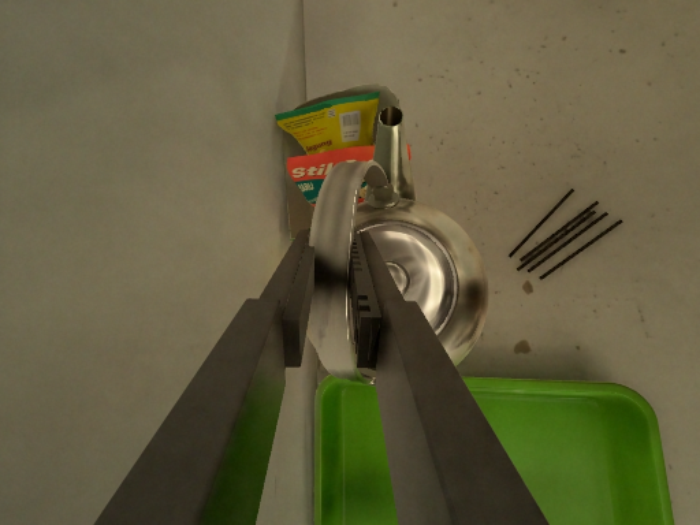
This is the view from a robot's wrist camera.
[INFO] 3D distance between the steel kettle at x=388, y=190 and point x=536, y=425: 36.2 cm
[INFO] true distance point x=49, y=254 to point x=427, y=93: 48.4 cm
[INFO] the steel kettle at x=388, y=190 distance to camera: 15.0 cm
